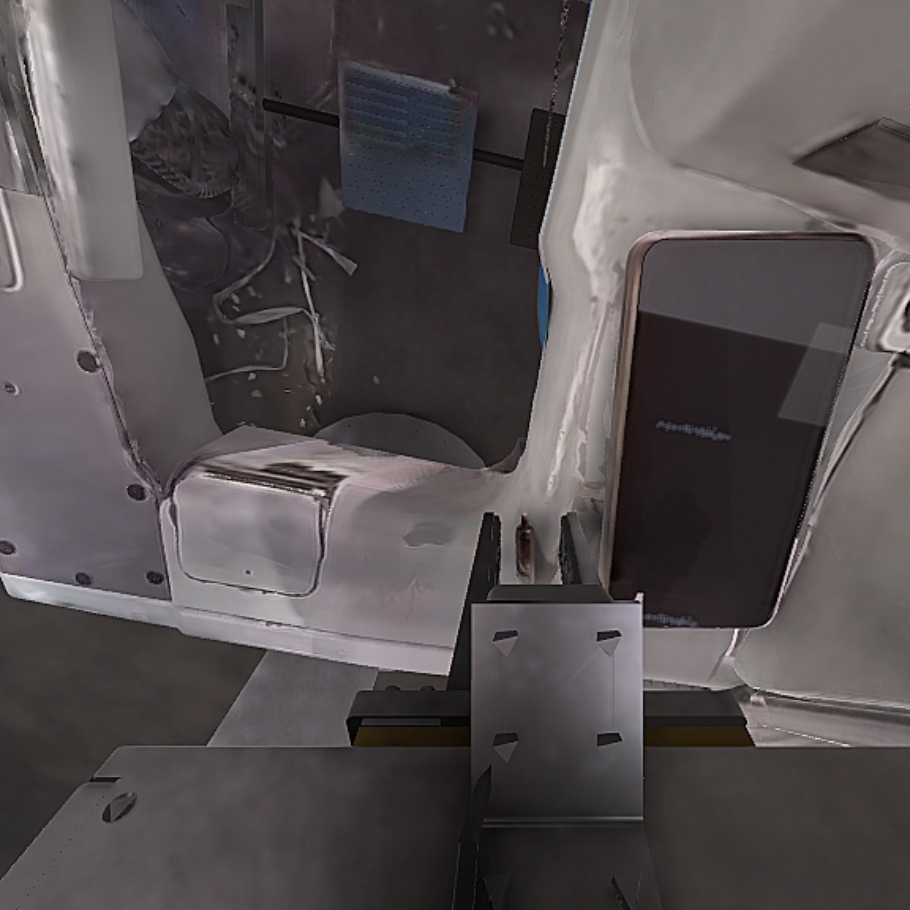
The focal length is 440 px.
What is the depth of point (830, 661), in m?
0.167
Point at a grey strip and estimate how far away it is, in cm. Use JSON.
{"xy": [253, 319], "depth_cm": 93.1}
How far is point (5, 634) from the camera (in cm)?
126.3
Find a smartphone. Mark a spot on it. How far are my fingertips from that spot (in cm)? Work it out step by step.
Where the fingertips would meet: pixel (530, 539), depth ≈ 18.6 cm
Smartphone: pixel (691, 430), depth ≈ 16.7 cm
Forward = object depth - fingertip depth = 16.7 - 18.6 = -1.9 cm
Right of the fingertips ≈ 6.0 cm
Down from the fingertips ≈ -4.4 cm
Distance = √(forward² + right² + down²) = √((-1.9)² + 6.0² + (-4.4)²) = 7.7 cm
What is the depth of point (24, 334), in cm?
17.2
